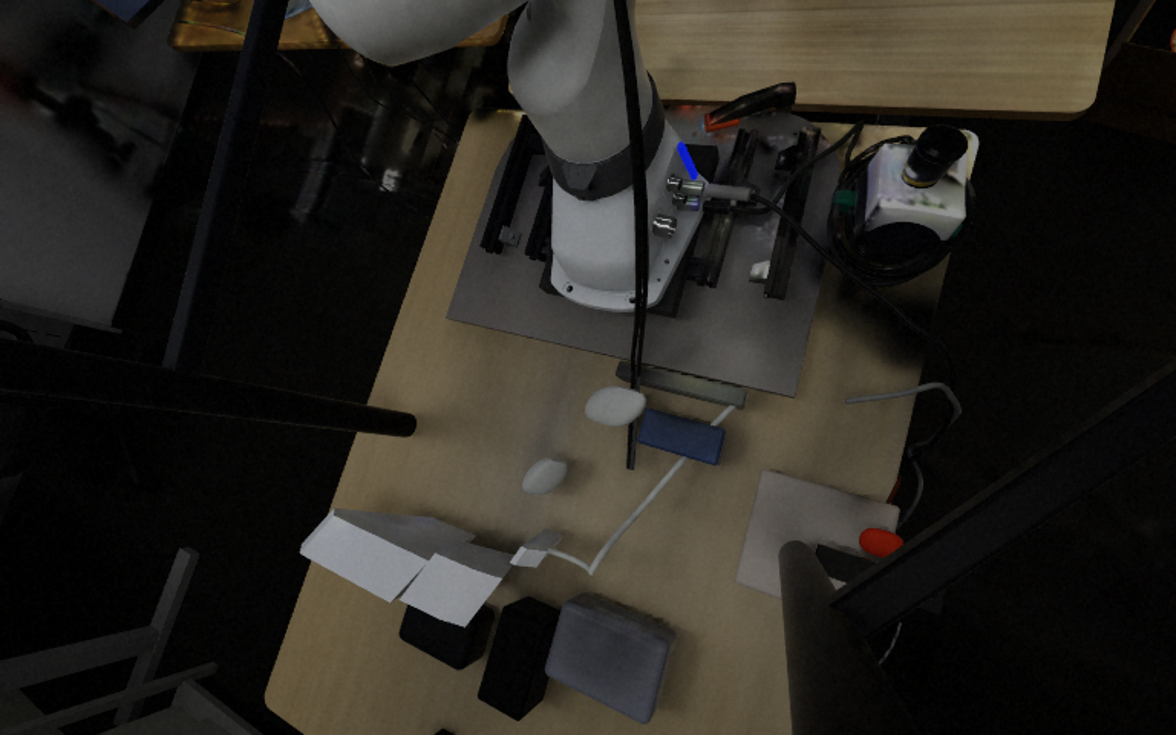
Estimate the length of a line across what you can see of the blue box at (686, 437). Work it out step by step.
Real size ≈ 8.9 cm
Edge pixels: (641, 426), (724, 448)
Apparent size = √((724 − 641)² + (448 − 426)²) = 86 px
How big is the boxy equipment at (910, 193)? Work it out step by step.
Real size ≈ 9.7 cm
Edge pixels: (908, 251), (912, 145)
Apparent size = √((912 − 908)² + (251 − 145)²) = 106 px
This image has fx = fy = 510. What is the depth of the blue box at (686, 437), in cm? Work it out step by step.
Depth = focal length × real size / apparent size = 510 × 8.9 / 86 = 52.8 cm
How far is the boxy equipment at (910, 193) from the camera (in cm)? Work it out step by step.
Depth = focal length × real size / apparent size = 510 × 9.7 / 106 = 46.7 cm
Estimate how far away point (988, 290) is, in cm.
124.5
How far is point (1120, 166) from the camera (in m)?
1.205
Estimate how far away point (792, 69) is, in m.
0.819
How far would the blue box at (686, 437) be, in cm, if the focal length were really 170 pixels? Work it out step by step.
Depth = focal length × real size / apparent size = 170 × 8.9 / 86 = 17.6 cm
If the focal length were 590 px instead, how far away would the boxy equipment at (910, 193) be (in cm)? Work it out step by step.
Depth = focal length × real size / apparent size = 590 × 9.7 / 106 = 54.0 cm
